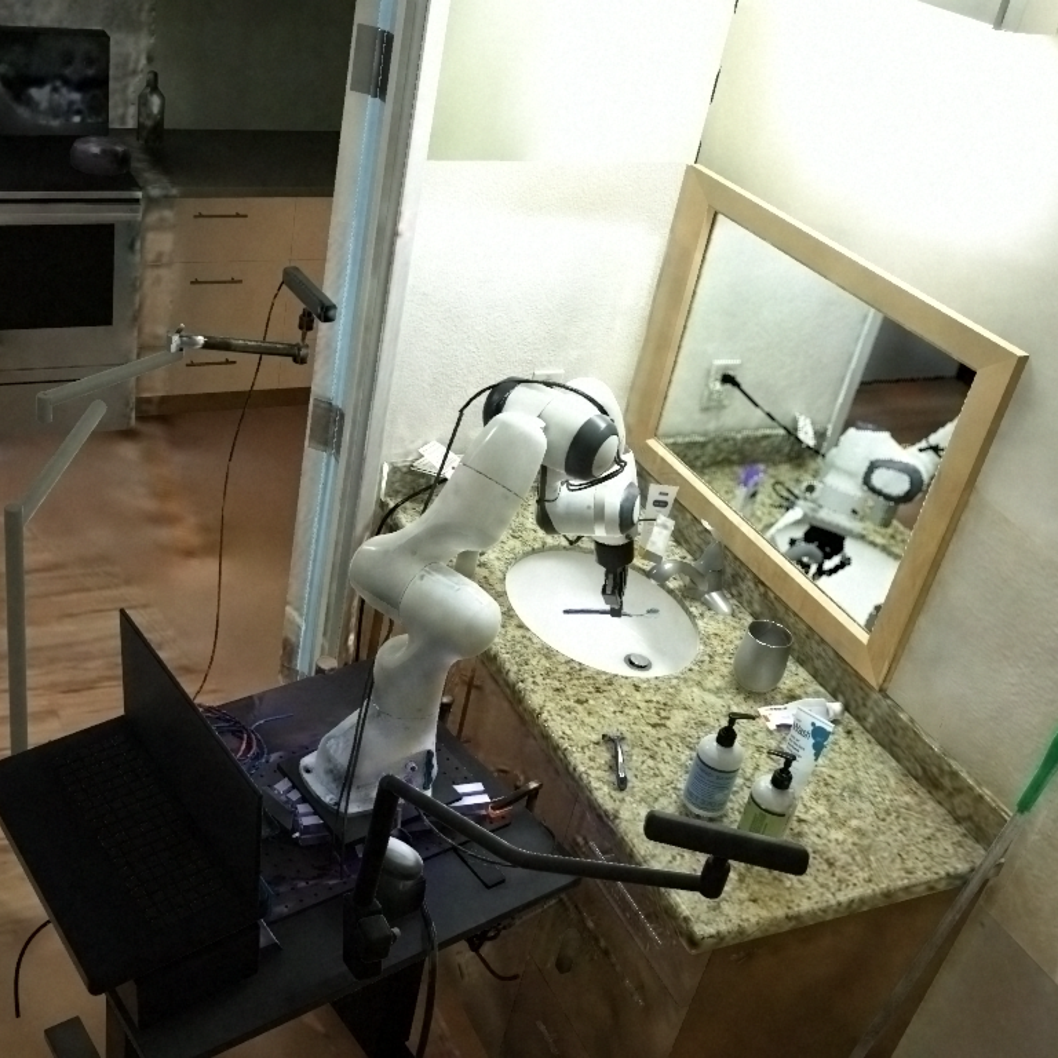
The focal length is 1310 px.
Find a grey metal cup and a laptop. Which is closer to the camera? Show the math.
Grey metal cup: pixel (765, 659), depth ≈ 224.7 cm
Laptop: pixel (142, 886), depth ≈ 172.7 cm
Compare the depths: 172.7 < 224.7
Closer: laptop
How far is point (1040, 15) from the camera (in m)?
1.725
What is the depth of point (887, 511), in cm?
217.3
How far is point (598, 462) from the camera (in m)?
1.934
